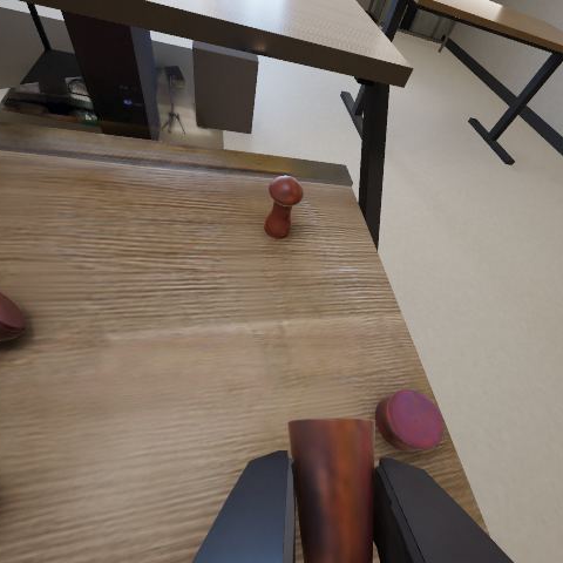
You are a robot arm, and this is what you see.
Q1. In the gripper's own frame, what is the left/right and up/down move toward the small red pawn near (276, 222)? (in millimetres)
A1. Go 31 millimetres left and 84 millimetres up.

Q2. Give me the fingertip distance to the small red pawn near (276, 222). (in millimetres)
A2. That's about 208 millimetres.

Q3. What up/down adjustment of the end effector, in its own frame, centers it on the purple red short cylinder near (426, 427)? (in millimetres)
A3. Move the gripper 52 millimetres down.

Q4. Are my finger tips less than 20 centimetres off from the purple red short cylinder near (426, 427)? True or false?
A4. True.

